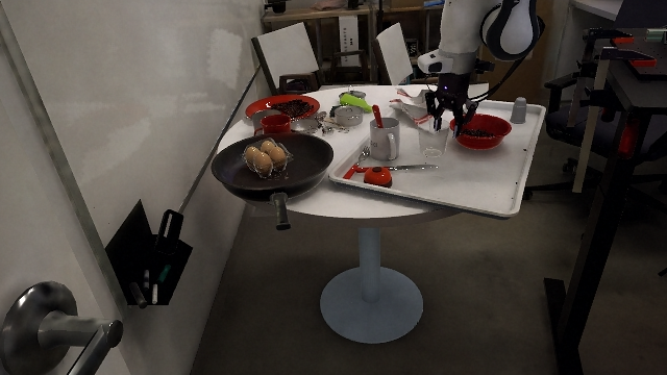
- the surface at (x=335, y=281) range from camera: 6.0ft
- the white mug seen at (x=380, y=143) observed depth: 3.8ft
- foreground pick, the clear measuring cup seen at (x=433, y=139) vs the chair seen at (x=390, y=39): the clear measuring cup
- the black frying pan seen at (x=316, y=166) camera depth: 3.9ft
